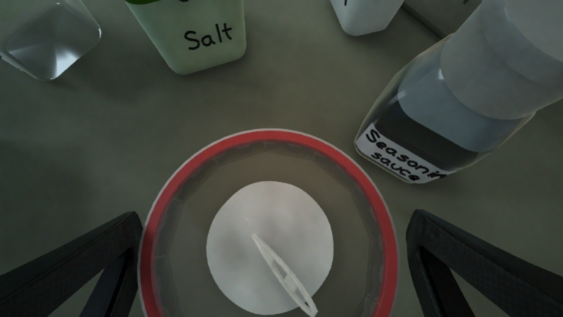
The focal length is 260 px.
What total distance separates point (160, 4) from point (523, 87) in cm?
16.3

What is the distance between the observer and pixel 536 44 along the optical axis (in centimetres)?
7.3

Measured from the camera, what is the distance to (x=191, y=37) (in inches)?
6.64

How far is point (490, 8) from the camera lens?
0.080 m

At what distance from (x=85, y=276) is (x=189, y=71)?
165mm

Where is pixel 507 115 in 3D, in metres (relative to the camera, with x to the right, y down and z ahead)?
(0.083, -0.016, 0.096)

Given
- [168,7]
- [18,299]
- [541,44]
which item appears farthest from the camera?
[168,7]

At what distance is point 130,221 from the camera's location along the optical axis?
0.281ft

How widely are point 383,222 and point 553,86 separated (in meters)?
0.064

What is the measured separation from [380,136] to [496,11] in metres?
0.079

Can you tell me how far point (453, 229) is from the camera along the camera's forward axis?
0.257 feet

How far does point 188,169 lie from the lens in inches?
3.64

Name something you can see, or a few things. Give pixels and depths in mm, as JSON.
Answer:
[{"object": "sauce bottle", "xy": [416, 150], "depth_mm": 141}, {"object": "white salt container", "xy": [188, 26], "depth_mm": 160}]

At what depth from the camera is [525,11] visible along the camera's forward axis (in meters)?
0.076

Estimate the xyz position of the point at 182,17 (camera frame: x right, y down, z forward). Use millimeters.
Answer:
(-57, -82, 153)

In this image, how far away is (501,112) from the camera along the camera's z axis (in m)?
0.095

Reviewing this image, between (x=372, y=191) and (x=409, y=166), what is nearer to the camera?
(x=372, y=191)
